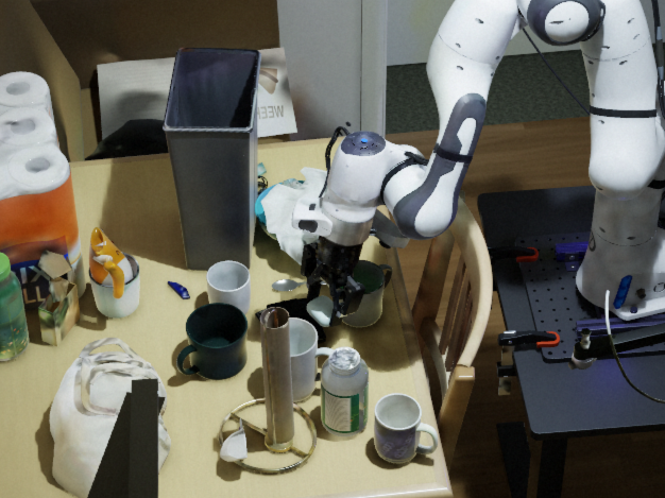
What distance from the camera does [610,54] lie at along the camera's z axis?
9.860 ft

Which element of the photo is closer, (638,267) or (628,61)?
(628,61)

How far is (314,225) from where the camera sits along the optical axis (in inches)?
122.71

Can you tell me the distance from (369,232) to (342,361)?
216mm

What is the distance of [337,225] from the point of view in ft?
10.178

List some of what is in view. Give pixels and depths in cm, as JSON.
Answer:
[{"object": "small cardboard box", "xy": [63, 293], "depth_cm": 333.6}, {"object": "kitchen roll holder", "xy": [279, 446], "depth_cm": 317.3}, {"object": "grey trash bin", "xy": [201, 149], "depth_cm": 325.9}, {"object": "chair", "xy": [477, 311], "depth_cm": 326.9}]

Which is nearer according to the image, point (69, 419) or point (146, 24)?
point (69, 419)

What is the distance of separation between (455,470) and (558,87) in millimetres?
1341

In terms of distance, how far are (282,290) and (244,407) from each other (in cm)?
27.9

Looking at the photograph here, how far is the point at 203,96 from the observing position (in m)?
3.444

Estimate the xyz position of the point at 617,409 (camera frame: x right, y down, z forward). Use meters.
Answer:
(0.481, 0.270, 3.238)

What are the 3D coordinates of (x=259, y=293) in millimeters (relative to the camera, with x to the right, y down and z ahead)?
(-131, 80, 3444)

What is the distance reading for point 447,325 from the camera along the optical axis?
3566 mm

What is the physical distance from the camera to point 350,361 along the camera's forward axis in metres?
3.112

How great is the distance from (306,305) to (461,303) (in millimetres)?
288

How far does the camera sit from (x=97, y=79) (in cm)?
436.6

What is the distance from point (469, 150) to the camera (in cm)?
301.3
